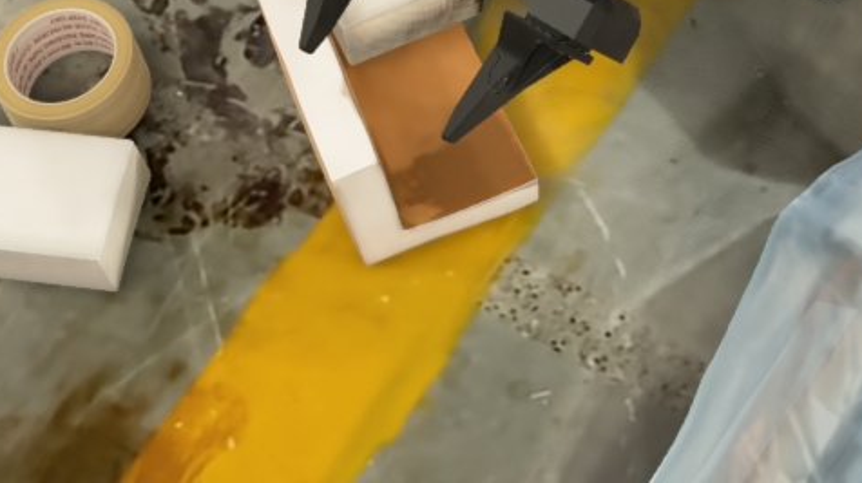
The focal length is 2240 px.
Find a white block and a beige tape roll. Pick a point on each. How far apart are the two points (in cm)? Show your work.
White block: at (2, 196), depth ≈ 142.2 cm
Beige tape roll: at (62, 18), depth ≈ 150.4 cm
Offset in the image plane ≈ 11.6 cm
Depth offset = 150.4 - 142.2 = 8.2 cm
Total distance = sqrt(offset in the image plane^2 + depth offset^2) = sqrt(11.6^2 + 8.2^2) = 14.2 cm
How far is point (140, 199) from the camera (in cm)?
145.9
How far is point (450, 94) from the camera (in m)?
1.454
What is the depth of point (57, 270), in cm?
141.5
